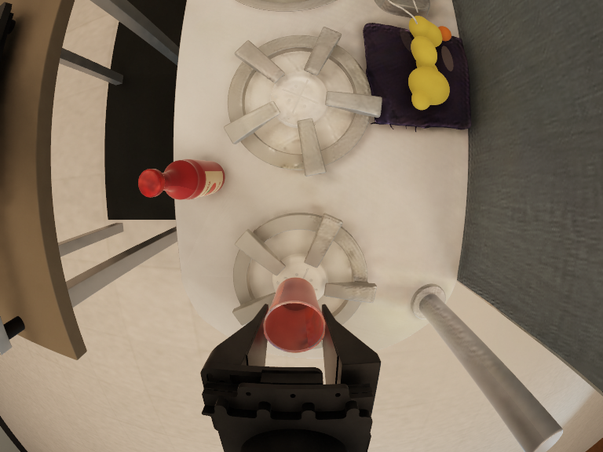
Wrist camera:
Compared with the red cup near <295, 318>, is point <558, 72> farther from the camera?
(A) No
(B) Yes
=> (A)
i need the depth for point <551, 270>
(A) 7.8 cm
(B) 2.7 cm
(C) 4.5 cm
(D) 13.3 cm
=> (D)
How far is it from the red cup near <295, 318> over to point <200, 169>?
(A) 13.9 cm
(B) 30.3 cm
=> (A)
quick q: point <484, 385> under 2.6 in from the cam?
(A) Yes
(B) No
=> (B)
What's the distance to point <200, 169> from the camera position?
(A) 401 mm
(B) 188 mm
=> (B)
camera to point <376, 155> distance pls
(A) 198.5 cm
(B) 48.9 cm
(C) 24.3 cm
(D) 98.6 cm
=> (C)
